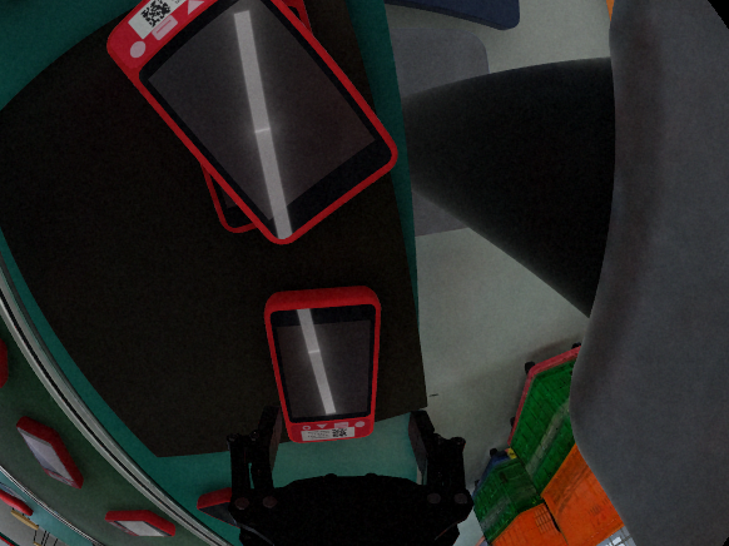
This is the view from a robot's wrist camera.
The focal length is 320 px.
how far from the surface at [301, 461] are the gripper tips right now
around 5.9 in
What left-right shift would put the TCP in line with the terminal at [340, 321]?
0.1 in left
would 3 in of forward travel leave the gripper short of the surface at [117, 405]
no
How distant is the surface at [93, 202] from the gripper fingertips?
around 7.5 in
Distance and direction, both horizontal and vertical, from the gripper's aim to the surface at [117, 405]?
7.5 in left; 1.5 in down
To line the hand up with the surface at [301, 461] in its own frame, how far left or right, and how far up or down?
1.5 in left; 4.7 in down
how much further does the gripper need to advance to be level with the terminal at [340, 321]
around 0.7 in
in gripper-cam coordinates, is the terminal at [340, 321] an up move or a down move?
up
